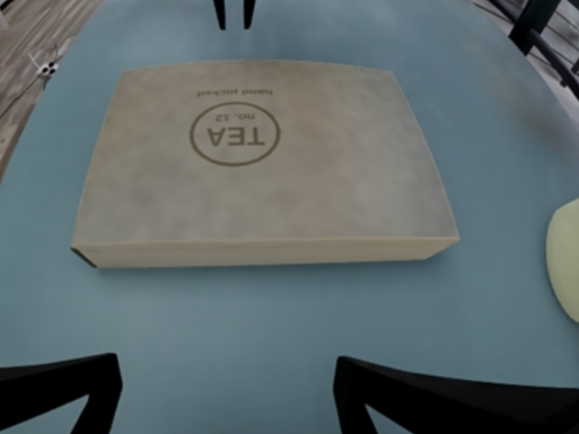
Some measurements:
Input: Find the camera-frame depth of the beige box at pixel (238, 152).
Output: 171 mm.
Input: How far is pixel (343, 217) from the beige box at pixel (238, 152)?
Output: 68 mm.
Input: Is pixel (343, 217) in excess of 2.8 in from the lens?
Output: Yes.
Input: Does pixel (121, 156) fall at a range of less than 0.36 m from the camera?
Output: Yes.
